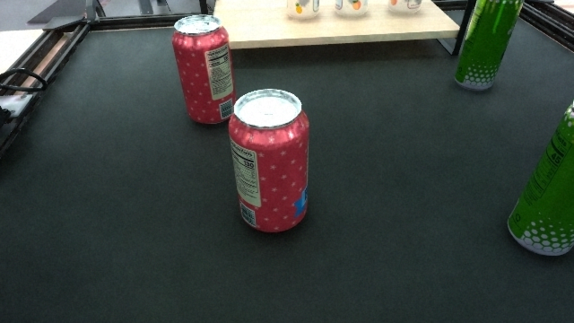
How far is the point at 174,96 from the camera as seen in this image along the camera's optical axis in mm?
555

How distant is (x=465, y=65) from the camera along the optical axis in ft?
1.757

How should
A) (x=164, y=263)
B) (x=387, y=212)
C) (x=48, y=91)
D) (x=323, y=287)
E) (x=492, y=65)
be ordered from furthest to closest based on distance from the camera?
(x=48, y=91), (x=492, y=65), (x=387, y=212), (x=164, y=263), (x=323, y=287)

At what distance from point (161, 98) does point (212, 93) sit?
12.7 centimetres

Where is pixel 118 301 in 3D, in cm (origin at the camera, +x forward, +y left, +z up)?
(31.3, 13.7, -11.4)

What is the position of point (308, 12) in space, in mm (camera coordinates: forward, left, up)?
(642, -35, 250)

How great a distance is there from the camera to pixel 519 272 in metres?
0.327

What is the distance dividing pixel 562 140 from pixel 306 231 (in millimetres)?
218

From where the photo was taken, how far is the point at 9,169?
0.440m

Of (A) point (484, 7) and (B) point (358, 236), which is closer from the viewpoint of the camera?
(B) point (358, 236)

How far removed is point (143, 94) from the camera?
56.0 centimetres

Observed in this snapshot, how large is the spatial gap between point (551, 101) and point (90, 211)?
23.34 inches

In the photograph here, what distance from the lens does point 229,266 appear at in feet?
1.102

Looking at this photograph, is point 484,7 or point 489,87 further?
point 489,87

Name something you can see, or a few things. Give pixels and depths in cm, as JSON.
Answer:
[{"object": "red can", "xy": [214, 69], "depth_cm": 44.5}, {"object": "green can", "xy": [500, 19], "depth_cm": 48.0}]

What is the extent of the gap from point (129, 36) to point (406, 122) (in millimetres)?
538

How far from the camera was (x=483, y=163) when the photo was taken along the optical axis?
432 millimetres

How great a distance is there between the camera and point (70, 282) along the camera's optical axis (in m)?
0.327
